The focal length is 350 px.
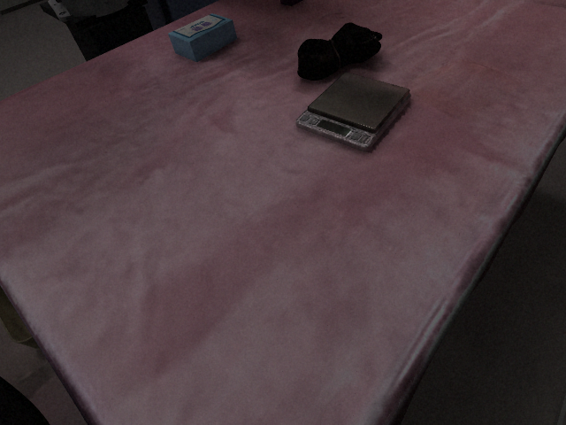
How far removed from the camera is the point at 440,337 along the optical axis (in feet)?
0.900

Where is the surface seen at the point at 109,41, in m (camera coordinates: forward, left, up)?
(0.791, 0.388, 0.382)

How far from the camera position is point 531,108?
435 millimetres

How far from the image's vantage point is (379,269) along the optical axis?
31.3 centimetres

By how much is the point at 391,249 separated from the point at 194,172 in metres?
0.242

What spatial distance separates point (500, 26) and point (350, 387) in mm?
624

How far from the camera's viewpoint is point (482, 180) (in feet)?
1.207

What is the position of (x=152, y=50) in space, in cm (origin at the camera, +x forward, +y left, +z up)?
(64.8, 23.9, 29.6)

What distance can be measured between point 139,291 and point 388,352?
22.2 centimetres

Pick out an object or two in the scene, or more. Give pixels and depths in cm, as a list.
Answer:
- digital scale [359,105]: 44.8 cm

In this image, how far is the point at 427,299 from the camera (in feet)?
0.948

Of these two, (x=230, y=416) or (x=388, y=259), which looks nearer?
(x=230, y=416)

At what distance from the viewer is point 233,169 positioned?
0.418 metres

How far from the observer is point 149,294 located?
0.321 meters

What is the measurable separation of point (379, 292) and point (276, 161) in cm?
19.8

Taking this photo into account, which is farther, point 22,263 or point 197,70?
point 197,70

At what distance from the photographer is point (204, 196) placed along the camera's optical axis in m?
0.394

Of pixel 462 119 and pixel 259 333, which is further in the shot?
pixel 462 119
